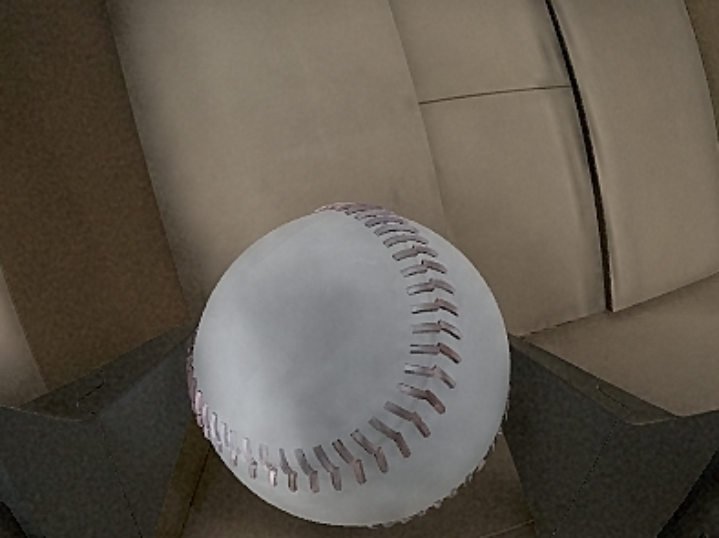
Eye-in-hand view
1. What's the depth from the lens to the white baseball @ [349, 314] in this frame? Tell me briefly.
Its depth is about 6.8cm.
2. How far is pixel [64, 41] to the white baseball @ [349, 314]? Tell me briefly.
~11.6cm
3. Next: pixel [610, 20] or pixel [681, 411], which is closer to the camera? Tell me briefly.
The closer one is pixel [681, 411].
